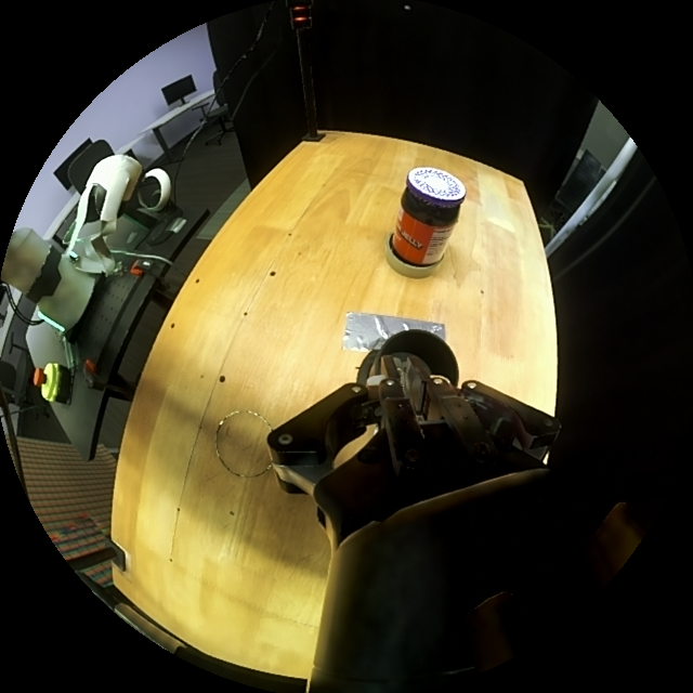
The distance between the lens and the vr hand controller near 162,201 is three hundred thirty-five millimetres.
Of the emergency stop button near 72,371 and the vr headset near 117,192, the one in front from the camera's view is the vr headset.
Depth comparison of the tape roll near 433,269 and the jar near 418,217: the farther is the tape roll.
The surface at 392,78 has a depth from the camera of three hundred nineteen millimetres.
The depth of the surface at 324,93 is three hundred ninety-four millimetres.
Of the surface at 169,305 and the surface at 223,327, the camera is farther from the surface at 169,305.
